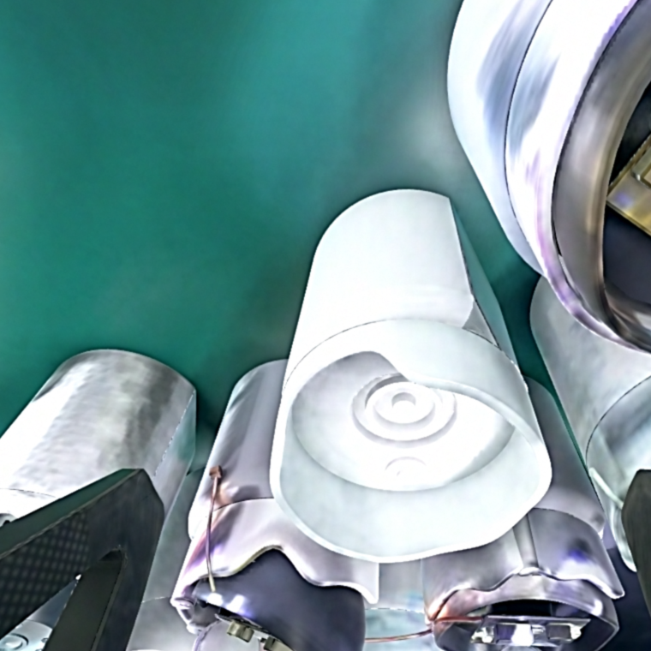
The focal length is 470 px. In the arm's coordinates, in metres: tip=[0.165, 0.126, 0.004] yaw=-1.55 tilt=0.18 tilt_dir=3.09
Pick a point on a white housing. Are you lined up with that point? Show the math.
White housing: pixel (395, 385)
Going straight down, the gripper lands at: (392, 363)
Gap right in the image ≈ 0.001 m
Gap up in the image ≈ -0.027 m
Image right, in the arm's axes = (cos(yaw), sin(yaw)) = (cos(-1.55), sin(-1.55)) = (0.021, -1.000)
Image up, in the arm's axes = (-sin(yaw), cos(yaw)) = (1.000, 0.021)
Move = gap right · image right + gap up · image up = 0.001 · (0.021, -1.000) + (-0.027) · (1.000, 0.021) = (-0.027, -0.002) m
Goal = tip + move = (0.165, 0.126) + (-0.027, -0.002) = (0.138, 0.124) m
Distance to move = √((-0.027)² + (-0.002)²) = 0.027 m
Lined up (within 0.02 m)? 0.027 ≥ 0.02, so no
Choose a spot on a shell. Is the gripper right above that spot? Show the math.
Shell: pixel (528, 623)
Going straight down, the gripper lands at: (392, 363)
Gap right in the image ≈ 0.055 m
Gap up in the image ≈ -0.111 m
Image right, in the arm's axes = (cos(yaw), sin(yaw)) = (cos(-1.55), sin(-1.55)) = (0.021, -1.000)
Image up, in the arm's axes = (-sin(yaw), cos(yaw)) = (1.000, 0.021)
Move = gap right · image right + gap up · image up = 0.055 · (0.021, -1.000) + (-0.111) · (1.000, 0.021) = (-0.110, -0.057) m
Goal = tip + move = (0.165, 0.126) + (-0.110, -0.057) = (0.055, 0.069) m
Distance to move = √((-0.110)² + (-0.057)²) = 0.124 m
Lined up (within 0.02 m)? 0.124 ≥ 0.02, so no
